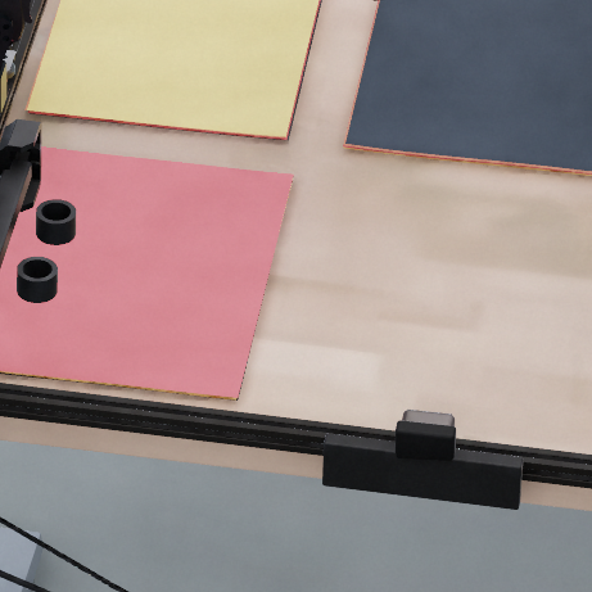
The Euclidean distance from the dark navy paper located at x=543, y=67 to point x=353, y=409 measures 0.50 m.
The distance from the camera to the dark navy paper located at x=543, y=67 is 4.69 m.
The estimated depth of point x=569, y=414 from the camera is 4.33 m.
A straight line from point x=339, y=287 to point x=285, y=316 would be 0.06 m long.
